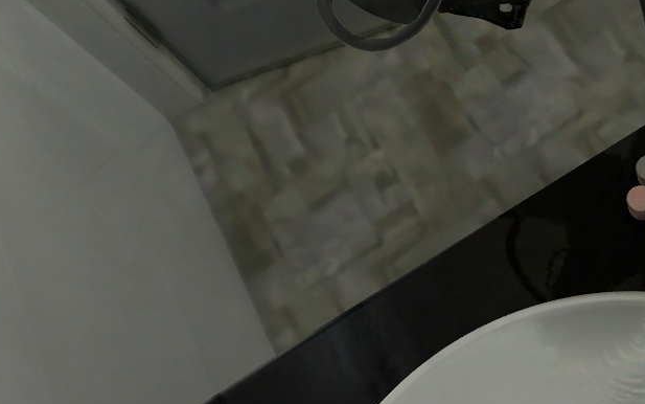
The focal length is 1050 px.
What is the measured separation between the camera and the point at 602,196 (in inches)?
35.02

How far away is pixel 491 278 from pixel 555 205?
0.084 m

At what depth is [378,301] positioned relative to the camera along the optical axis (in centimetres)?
93.6

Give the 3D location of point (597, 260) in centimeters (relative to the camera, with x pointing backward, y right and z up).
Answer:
(-87.2, 23.0, -4.9)

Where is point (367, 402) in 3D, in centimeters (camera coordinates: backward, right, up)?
(-90.7, 3.9, -17.0)

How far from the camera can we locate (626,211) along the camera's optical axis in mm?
876

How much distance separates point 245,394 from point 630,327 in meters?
0.369

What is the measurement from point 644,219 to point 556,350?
163 millimetres

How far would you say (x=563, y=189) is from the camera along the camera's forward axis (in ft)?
2.970

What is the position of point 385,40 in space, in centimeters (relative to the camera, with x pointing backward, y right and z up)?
(-61.1, 3.7, 9.5)

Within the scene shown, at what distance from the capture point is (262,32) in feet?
6.272

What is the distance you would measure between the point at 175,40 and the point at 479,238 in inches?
43.43

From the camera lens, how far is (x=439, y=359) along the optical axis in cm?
75.7

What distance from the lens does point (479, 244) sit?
3.012 feet

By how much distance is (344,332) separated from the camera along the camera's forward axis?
939 mm

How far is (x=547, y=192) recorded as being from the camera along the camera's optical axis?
91.1 cm
